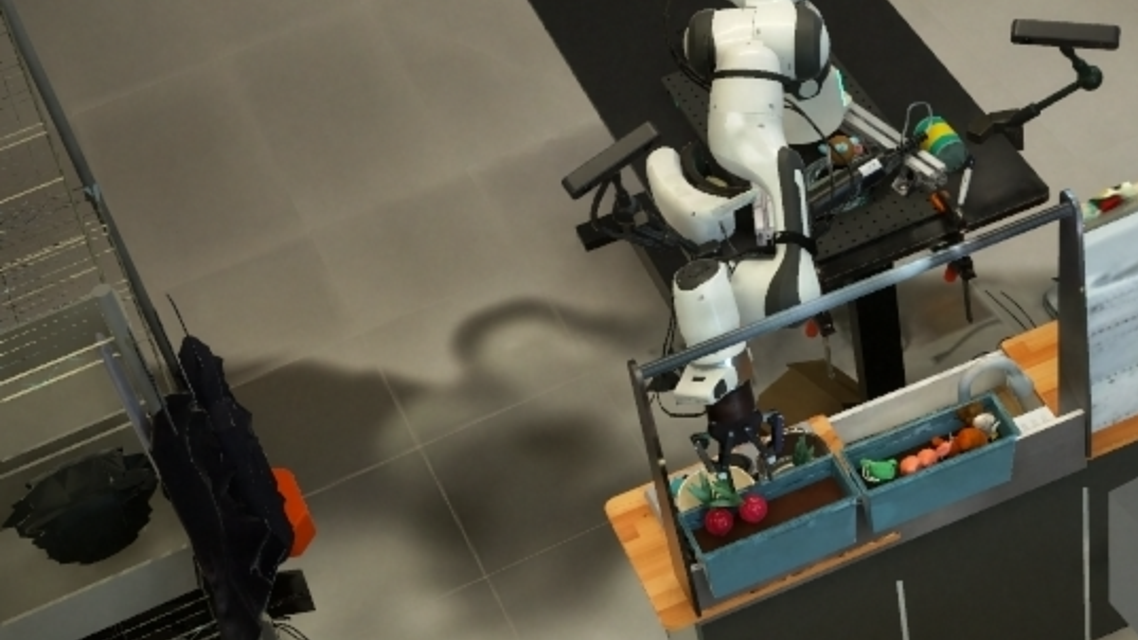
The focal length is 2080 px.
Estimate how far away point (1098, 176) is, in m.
4.599
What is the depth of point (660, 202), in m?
3.574
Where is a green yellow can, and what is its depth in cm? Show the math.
Position in the image: (941, 145)
Opposite edges: (921, 122), (960, 165)
Apparent size = sqrt((960 - 921)^2 + (165 - 122)^2) = 58 px
True size ≈ 10.0 cm
Depth = focal length * true size / apparent size = 2080 * 10.0 / 58 = 358.6 cm
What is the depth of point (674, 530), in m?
3.060
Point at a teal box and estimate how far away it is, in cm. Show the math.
Position in the image: (825, 494)
Opposite edges: (695, 556), (858, 491)
Apparent size = sqrt((858 - 695)^2 + (556 - 491)^2) = 175 px
True size ≈ 26.4 cm
Depth = focal length * true size / apparent size = 2080 * 26.4 / 175 = 313.8 cm
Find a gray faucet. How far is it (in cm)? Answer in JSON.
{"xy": [982, 365], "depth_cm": 317.3}
